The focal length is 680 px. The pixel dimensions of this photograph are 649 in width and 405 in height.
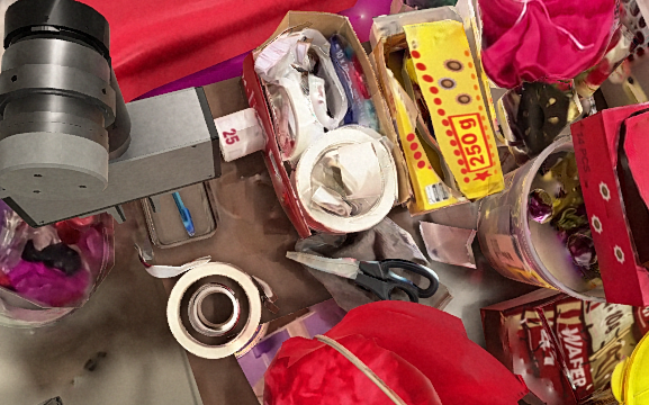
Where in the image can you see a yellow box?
(414,101)

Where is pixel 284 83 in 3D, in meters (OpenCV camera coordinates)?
(-0.042, -0.123, 0.713)

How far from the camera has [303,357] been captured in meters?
0.680

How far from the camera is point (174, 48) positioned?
98.1 centimetres

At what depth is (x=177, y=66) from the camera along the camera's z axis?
979 mm

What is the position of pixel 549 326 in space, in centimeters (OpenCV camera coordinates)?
(24.8, 13.7, 74.6)

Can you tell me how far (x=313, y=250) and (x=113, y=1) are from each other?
1.592 ft

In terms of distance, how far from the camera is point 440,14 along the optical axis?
0.800m

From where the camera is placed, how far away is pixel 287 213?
0.774 meters

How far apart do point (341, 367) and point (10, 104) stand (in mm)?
440

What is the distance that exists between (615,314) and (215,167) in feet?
1.618

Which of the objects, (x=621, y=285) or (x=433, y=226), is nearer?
(x=621, y=285)

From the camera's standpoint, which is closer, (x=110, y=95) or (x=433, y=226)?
(x=110, y=95)

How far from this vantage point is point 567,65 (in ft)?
2.401

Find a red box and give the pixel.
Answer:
[639, 226]

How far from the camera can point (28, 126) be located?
0.317 metres

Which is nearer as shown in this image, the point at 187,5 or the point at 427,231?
the point at 427,231

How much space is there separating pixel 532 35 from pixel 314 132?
26.0cm

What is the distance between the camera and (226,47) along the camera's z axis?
3.260 feet

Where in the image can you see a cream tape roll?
[225,350]
